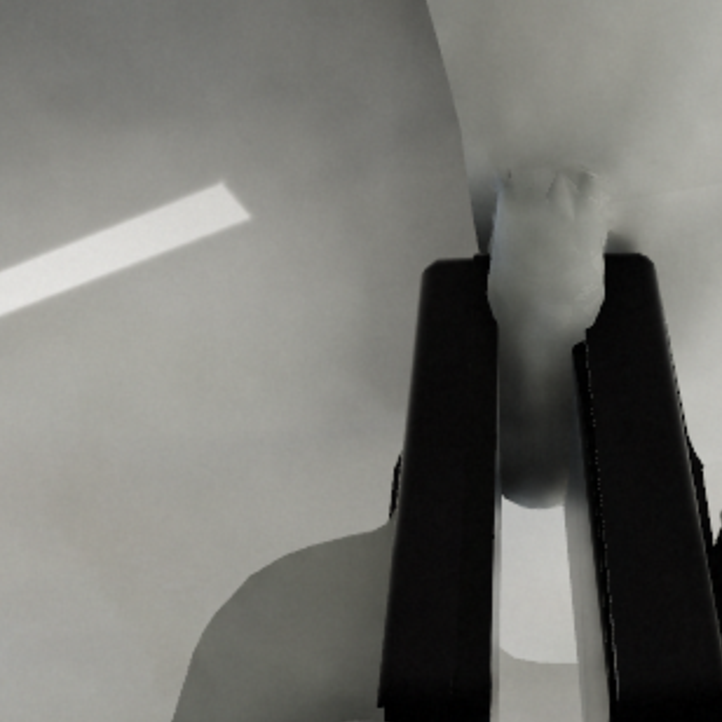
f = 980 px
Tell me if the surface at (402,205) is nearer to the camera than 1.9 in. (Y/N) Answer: N
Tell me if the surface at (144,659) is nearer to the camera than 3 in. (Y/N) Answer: N
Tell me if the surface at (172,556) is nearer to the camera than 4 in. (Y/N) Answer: N
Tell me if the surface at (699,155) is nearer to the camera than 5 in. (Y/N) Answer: Y
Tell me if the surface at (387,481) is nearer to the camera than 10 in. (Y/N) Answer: Y
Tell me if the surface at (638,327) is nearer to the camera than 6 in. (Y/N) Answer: Y
